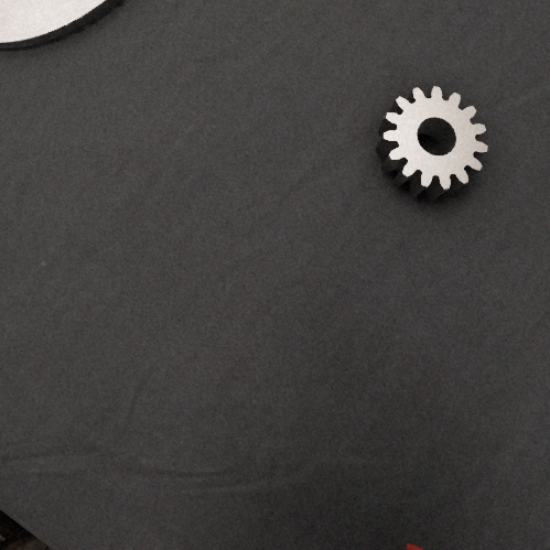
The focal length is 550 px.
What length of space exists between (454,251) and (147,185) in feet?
0.45

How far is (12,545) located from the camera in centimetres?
64.6

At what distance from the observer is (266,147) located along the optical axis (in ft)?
0.78

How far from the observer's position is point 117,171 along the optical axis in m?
0.24

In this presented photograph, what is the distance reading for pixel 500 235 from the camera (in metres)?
0.23

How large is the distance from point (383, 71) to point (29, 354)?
0.21 m

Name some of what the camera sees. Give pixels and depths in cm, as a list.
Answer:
- silver gear (430, 166): 20.7 cm

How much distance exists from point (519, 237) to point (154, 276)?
0.16 m

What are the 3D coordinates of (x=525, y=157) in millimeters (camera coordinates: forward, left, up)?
(230, -111, 56)

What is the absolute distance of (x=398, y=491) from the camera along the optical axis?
0.23 m

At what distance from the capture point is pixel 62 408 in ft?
0.80

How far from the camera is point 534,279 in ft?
0.75

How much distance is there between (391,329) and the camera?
233 mm

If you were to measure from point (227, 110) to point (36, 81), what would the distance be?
3.79 inches

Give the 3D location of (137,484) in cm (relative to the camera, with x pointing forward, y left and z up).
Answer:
(24.1, 6.5, -9.8)
